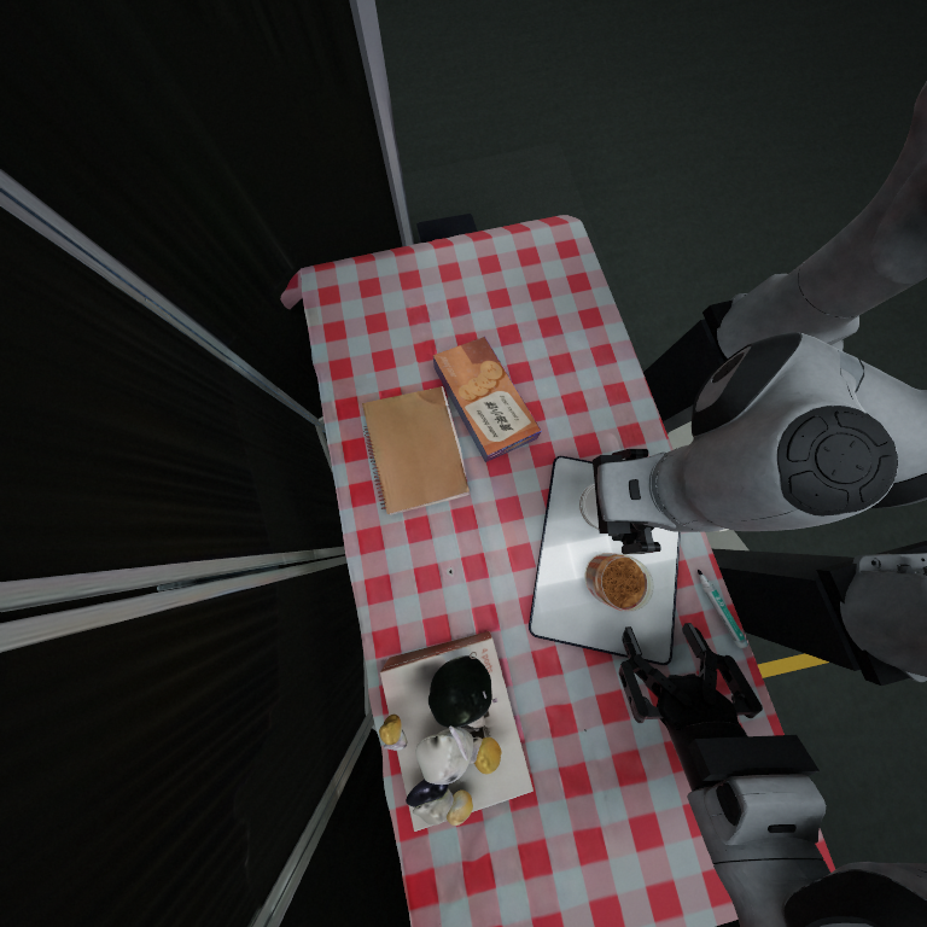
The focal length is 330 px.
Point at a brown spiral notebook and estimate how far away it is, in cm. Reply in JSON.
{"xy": [429, 458], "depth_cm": 58.5}
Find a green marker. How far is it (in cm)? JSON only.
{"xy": [715, 601], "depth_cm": 53.3}
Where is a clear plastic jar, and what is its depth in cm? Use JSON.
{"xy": [607, 583], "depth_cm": 50.2}
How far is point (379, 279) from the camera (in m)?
0.68
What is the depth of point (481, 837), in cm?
47.9
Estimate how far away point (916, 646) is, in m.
0.45
